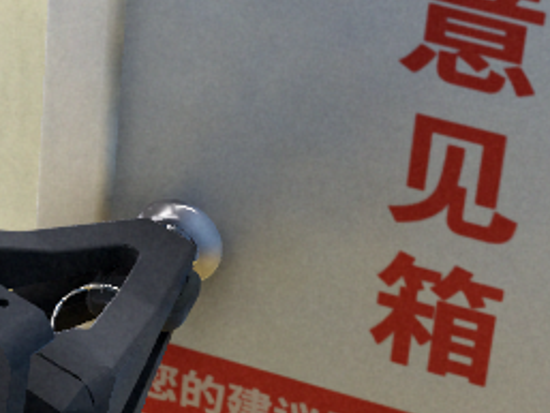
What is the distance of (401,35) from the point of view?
602mm

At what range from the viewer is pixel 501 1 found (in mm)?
590

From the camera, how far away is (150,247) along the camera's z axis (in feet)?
2.061

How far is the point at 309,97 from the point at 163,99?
33mm

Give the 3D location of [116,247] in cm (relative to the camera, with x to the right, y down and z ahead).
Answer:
(-3.3, 0.9, 62.6)

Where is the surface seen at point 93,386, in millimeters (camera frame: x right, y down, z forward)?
(-34, 34, 562)

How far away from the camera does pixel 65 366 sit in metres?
0.563

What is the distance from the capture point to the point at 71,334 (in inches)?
22.64

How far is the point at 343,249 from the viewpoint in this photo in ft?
2.075

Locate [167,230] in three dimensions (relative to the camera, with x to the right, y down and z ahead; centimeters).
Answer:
(-2.3, 0.5, 63.7)

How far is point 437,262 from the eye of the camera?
2.053 ft

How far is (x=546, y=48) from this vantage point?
59.2cm

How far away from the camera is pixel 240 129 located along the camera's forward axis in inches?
24.67
